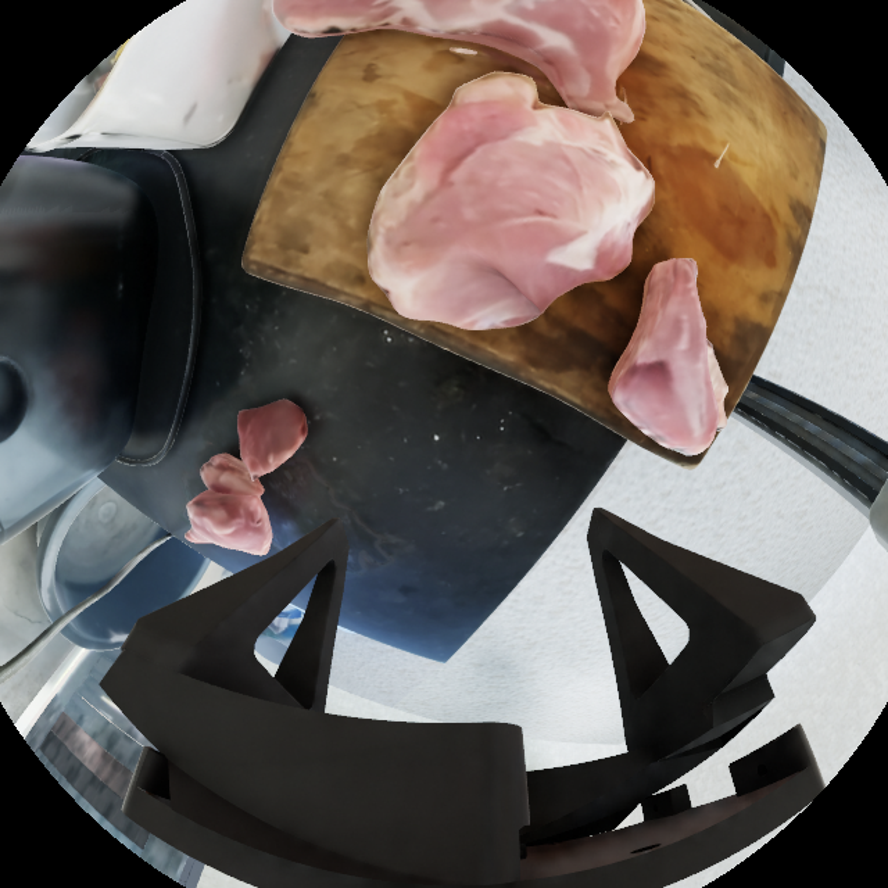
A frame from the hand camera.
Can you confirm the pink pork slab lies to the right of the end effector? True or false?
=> true
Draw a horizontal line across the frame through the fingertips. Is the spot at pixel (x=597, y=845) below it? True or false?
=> True.
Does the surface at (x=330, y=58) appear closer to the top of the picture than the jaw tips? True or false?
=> True.
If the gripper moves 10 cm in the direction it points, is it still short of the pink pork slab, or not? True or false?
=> false
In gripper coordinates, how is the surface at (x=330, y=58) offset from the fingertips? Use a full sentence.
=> Seen from the gripper's frame, the fingertips reach the surface at (x=330, y=58) by moving 7.0 cm to the left, 21.3 cm up and 9.5 cm forward.
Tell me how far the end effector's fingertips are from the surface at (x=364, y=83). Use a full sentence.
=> The gap from the gripper tips to the surface at (x=364, y=83) is around 21.5 cm.
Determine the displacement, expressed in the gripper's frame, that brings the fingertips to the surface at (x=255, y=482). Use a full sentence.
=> The hand-frame displacement from the fingertips to the surface at (x=255, y=482) is 13.8 cm to the left, 4.6 cm down and 8.8 cm forward.
